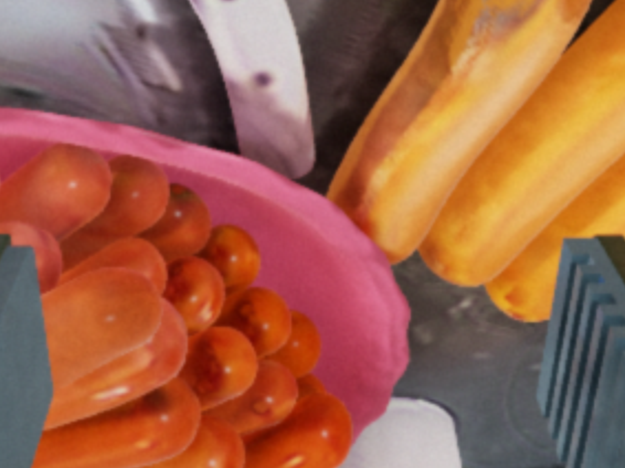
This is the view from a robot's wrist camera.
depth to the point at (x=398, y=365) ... 315 mm
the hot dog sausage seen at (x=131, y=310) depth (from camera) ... 227 mm
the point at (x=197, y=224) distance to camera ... 285 mm
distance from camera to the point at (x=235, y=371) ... 282 mm
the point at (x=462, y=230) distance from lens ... 288 mm
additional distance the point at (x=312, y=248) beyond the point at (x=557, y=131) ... 40 mm
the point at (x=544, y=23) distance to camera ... 224 mm
